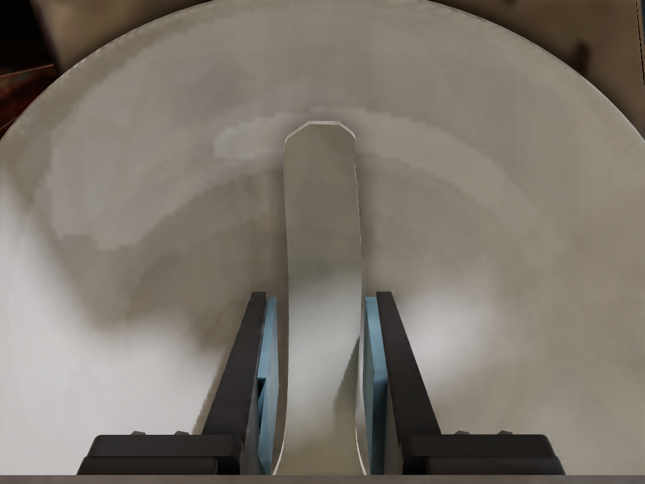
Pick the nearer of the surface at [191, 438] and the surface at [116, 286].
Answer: the surface at [191, 438]
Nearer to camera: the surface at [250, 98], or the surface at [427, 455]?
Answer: the surface at [427, 455]
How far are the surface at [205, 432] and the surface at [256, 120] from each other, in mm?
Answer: 90 millimetres
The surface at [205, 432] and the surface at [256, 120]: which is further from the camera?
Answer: the surface at [256, 120]
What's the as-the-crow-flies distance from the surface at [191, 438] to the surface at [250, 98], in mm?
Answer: 95 millimetres
